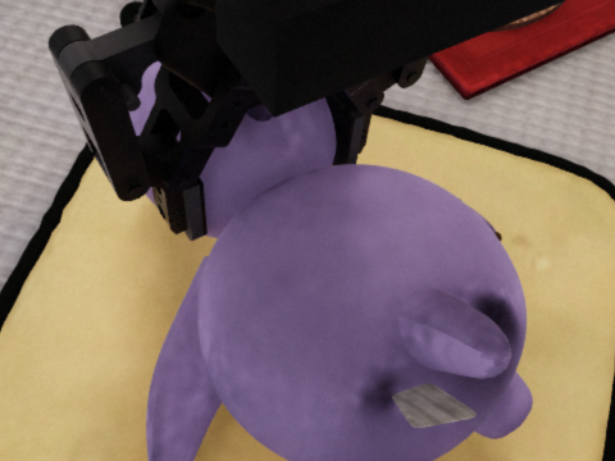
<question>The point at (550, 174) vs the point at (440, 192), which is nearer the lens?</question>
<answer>point at (440, 192)</answer>
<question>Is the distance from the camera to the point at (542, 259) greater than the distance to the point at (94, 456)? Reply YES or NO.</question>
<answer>YES</answer>
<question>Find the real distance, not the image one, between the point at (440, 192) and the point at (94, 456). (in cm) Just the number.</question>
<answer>17.8</answer>
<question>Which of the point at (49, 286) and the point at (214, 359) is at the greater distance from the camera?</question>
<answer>point at (49, 286)</answer>
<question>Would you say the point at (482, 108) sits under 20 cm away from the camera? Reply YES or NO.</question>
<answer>NO</answer>
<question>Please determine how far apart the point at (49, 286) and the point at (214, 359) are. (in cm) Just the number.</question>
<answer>13.0</answer>
